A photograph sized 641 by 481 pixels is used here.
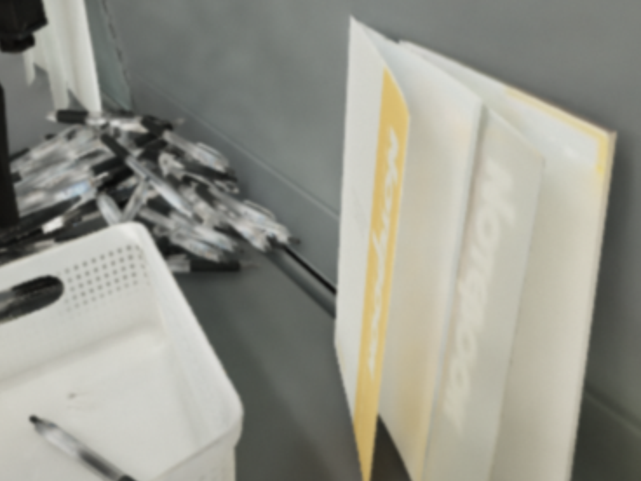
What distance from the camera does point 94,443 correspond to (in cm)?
49.3

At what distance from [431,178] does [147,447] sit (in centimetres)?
22.0

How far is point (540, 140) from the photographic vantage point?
1.099ft

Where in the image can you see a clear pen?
(117,478)

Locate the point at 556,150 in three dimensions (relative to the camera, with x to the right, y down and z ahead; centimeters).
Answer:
(8.5, -3.2, 32.8)

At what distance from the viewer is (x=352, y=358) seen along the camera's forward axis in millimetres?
476

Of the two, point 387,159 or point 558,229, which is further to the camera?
point 387,159

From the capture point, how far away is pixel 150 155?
76.0 cm

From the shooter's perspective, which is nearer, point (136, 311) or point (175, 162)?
point (136, 311)

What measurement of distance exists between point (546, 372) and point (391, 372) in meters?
0.109

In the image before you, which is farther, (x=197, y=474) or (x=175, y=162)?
(x=175, y=162)

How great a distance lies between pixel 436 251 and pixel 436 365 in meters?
0.050

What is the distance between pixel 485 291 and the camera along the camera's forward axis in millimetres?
350

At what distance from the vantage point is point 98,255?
56.0cm

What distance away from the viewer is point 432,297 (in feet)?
1.281

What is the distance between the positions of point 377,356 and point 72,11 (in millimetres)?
694

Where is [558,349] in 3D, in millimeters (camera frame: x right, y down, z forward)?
(93, 43, 353)

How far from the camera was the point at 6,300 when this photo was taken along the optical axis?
0.641m
